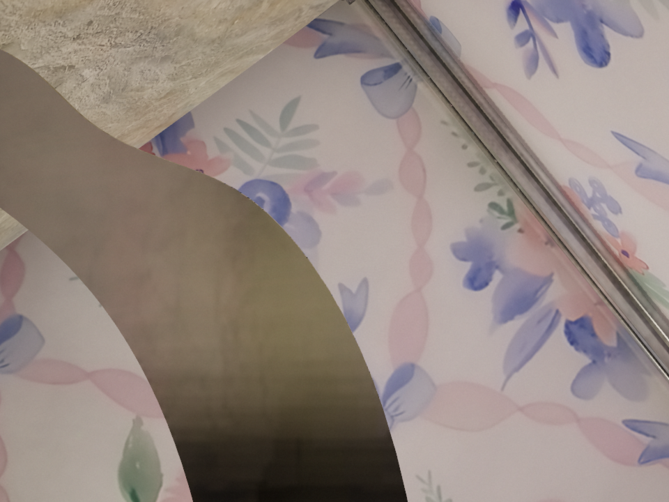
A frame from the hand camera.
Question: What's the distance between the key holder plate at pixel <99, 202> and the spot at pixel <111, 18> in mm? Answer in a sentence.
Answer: Going straight from the key holder plate at pixel <99, 202> to the spot at pixel <111, 18> covers 466 mm.

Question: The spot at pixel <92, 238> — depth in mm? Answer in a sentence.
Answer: From the viewpoint of this photo, the spot at pixel <92, 238> is 83 mm away.

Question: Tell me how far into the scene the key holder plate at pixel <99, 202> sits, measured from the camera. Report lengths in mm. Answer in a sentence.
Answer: Judging by eye, the key holder plate at pixel <99, 202> is 82 mm from the camera.

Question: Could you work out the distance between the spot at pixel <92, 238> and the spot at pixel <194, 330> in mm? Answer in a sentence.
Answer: The spot at pixel <92, 238> and the spot at pixel <194, 330> are 14 mm apart.

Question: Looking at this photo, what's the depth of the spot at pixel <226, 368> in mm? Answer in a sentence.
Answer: From the lens, the spot at pixel <226, 368> is about 85 mm away.

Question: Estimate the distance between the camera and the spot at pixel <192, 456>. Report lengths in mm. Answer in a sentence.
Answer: The camera sees the spot at pixel <192, 456> at a depth of 86 mm.

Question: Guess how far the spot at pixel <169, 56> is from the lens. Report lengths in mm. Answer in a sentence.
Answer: From the lens, the spot at pixel <169, 56> is about 627 mm away.

